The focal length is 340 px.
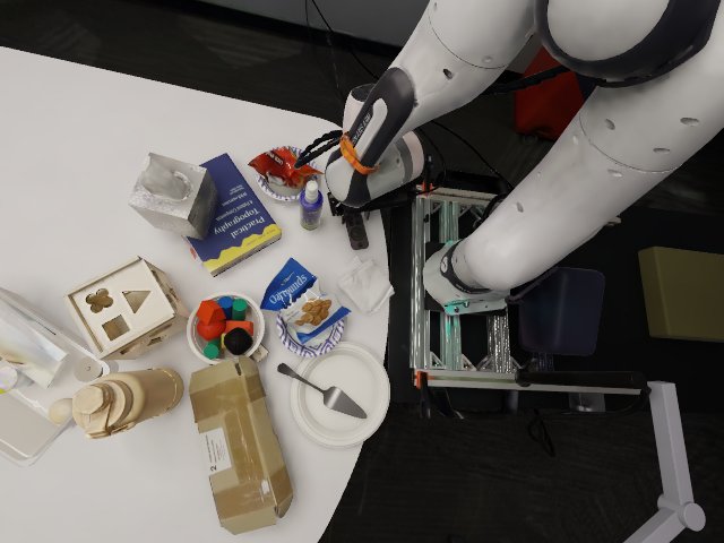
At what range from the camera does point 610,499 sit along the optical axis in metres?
1.619

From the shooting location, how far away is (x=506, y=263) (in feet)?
1.489

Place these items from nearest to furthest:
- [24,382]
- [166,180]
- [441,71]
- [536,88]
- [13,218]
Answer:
[441,71] → [166,180] → [24,382] → [13,218] → [536,88]

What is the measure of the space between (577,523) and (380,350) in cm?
153.0

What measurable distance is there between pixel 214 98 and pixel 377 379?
2.733 feet

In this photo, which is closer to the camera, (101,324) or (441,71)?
(441,71)

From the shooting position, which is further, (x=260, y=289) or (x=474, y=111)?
(x=474, y=111)

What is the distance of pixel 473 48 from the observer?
13.33 inches

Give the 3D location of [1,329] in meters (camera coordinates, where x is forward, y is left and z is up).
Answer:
(0.615, 0.644, -0.104)

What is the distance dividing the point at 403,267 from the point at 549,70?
1.763ft

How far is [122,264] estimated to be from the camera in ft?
2.103

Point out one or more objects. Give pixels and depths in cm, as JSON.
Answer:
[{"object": "tan water bottle", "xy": [154, 389], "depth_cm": 59.3}, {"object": "long brown cardboard box", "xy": [238, 404], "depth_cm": 67.3}, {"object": "white plate", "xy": [365, 367], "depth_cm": 81.0}, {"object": "wooden shape sorter cube", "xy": [130, 309], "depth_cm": 63.6}, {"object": "blue book", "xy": [242, 209], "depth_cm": 80.6}, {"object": "blue snack bag", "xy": [294, 287], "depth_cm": 74.5}]

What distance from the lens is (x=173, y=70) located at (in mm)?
1760

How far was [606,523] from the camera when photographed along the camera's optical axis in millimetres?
1590

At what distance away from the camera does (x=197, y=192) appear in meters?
0.666

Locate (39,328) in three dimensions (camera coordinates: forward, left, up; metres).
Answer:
(0.642, 0.602, -0.107)

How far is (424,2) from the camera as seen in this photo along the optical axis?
1692 millimetres

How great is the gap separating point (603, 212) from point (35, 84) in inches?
48.09
